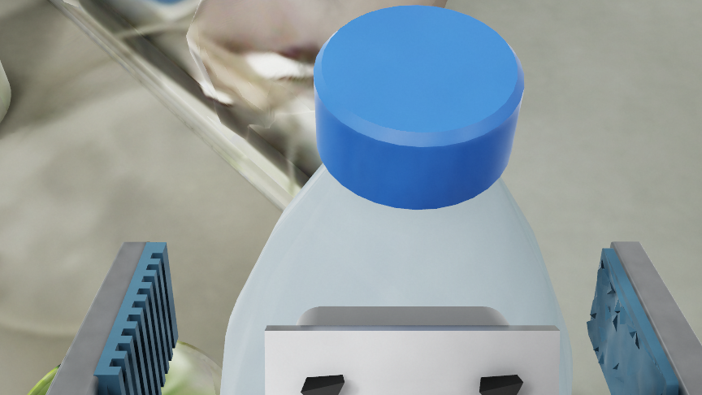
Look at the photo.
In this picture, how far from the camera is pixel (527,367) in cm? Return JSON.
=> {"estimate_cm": 7.8}
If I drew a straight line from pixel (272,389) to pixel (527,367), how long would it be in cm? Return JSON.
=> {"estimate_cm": 2.4}
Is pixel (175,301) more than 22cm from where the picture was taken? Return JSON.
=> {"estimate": true}
